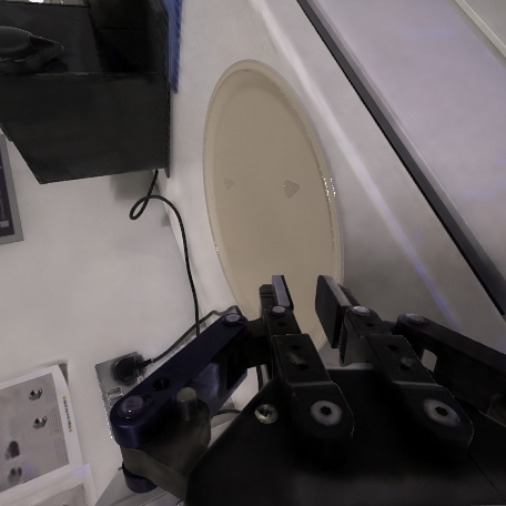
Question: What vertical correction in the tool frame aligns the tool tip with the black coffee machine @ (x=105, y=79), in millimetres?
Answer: Up 160mm

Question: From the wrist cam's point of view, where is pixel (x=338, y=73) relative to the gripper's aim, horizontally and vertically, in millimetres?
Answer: Right 33mm; up 118mm

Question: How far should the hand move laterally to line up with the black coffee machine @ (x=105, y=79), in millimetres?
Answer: Left 226mm

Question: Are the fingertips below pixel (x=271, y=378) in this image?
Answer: No

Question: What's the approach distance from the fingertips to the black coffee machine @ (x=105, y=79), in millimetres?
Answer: 352mm

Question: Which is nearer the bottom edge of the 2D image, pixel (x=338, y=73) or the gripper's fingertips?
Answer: The gripper's fingertips

